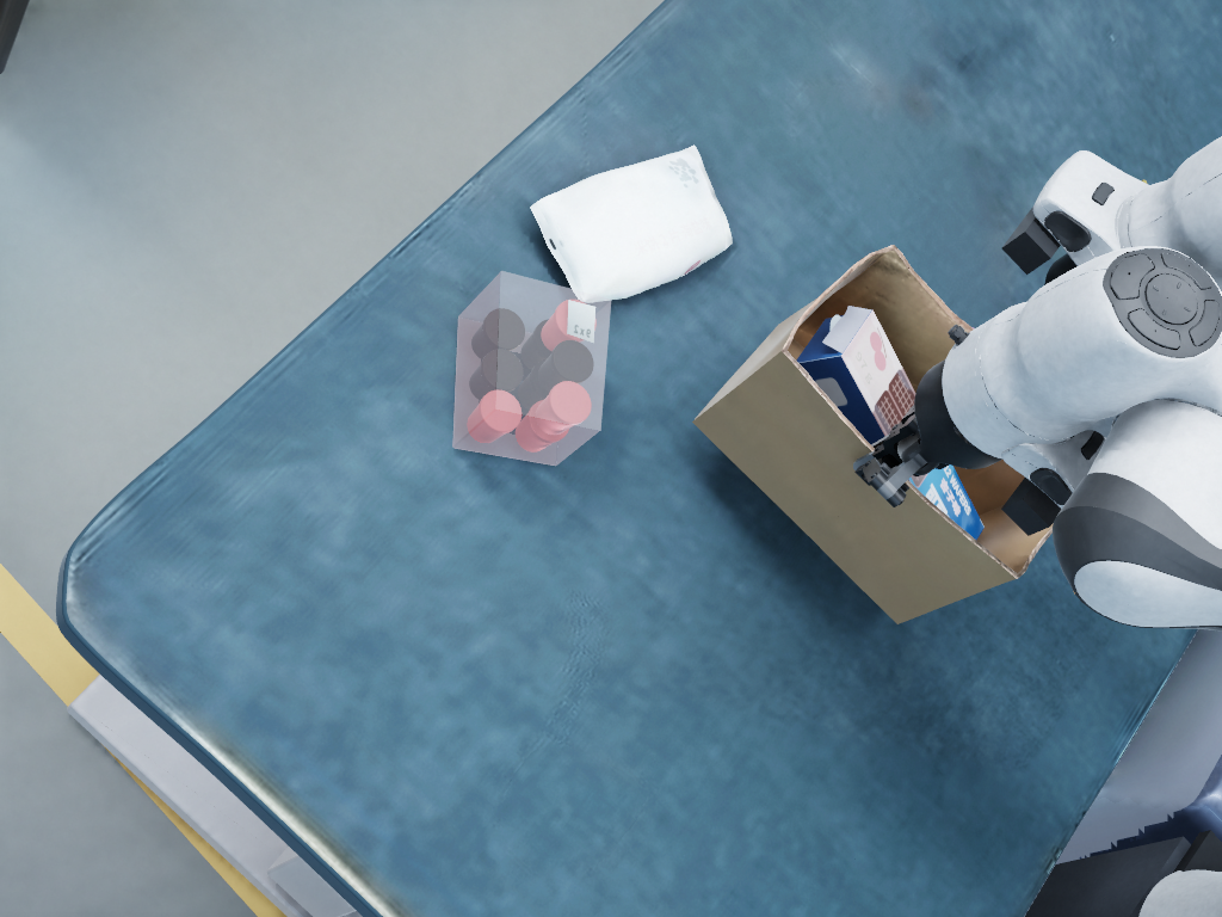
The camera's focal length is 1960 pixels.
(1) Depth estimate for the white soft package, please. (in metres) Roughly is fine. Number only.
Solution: 1.5
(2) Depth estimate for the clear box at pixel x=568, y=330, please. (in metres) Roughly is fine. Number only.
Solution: 1.4
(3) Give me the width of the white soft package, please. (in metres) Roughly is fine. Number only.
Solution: 0.1
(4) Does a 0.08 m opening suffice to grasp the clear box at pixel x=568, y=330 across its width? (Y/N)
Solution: N
